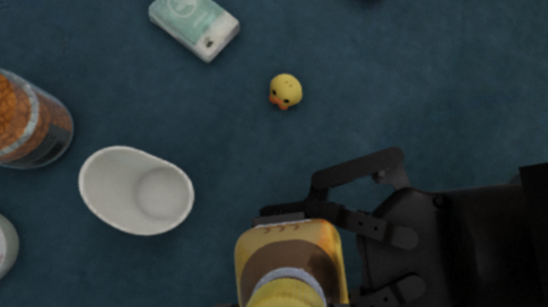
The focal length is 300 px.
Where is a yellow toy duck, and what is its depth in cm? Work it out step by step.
Pixel: (285, 91)
Opposite edges: (285, 74), (285, 109)
Apparent span = 109 - 74 = 35 px
Real span: about 3.7 cm
Distance from the camera = focal length * real span / apparent span = 300 * 3.7 / 35 = 31.7 cm
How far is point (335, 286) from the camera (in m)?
0.142
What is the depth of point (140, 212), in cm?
27.9
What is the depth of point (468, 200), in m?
0.166
